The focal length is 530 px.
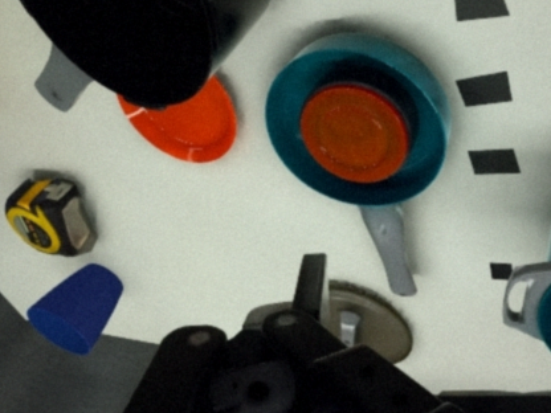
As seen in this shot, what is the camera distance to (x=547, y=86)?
273 mm

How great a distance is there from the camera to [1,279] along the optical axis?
0.780 meters

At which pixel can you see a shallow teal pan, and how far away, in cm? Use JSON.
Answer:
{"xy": [387, 236], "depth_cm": 36.7}

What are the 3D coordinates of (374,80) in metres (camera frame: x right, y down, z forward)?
(0.056, -0.072, 0.298)

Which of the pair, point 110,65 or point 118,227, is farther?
point 118,227

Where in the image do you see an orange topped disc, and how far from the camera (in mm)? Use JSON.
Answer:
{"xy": [368, 126], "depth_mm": 309}

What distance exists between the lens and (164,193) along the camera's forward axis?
0.484 meters

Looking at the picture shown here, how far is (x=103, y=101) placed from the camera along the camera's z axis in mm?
436

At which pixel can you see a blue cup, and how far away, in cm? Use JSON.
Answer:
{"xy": [88, 295], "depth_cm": 58.9}

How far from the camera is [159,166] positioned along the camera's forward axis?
0.460 m

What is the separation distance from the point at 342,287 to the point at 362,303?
2.2cm

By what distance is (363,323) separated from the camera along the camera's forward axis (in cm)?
46.9

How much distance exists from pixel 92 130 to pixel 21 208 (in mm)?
114

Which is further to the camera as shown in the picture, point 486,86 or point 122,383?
point 122,383

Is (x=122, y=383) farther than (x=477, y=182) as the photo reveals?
Yes

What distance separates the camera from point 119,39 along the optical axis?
0.320m

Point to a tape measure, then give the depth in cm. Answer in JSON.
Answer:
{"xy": [45, 216], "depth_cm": 50.9}

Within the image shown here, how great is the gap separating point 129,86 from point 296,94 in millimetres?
103

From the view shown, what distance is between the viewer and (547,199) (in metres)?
0.317

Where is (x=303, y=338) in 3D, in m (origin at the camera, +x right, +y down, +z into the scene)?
(0.006, 0.028, 0.112)

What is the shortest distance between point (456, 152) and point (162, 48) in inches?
7.50
